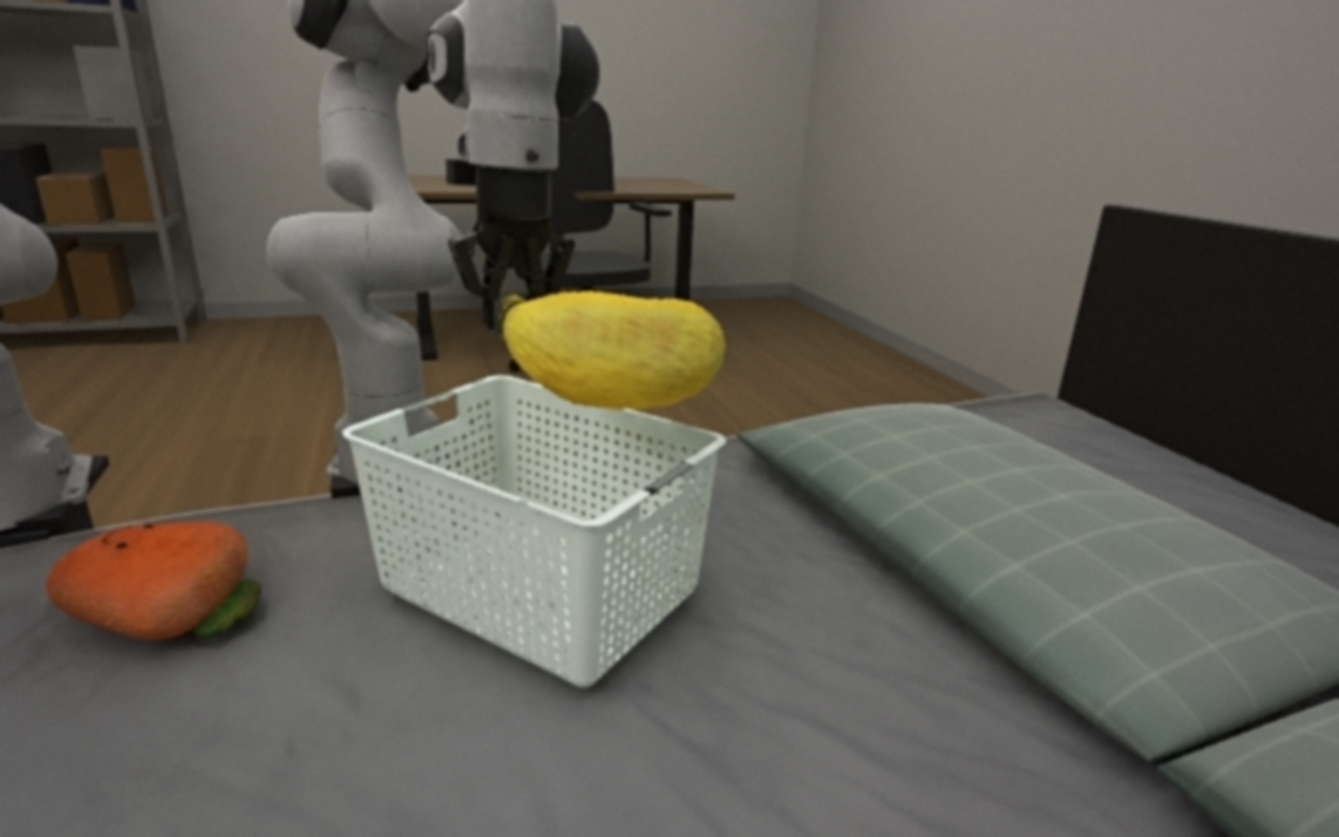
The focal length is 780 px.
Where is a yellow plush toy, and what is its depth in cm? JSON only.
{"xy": [553, 346], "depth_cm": 73.9}
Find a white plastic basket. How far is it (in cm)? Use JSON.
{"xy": [579, 579], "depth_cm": 70.4}
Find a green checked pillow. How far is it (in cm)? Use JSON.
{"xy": [1050, 579], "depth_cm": 84.4}
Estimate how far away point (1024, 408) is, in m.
1.591
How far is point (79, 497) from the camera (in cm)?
107.1
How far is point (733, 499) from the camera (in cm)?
117.4
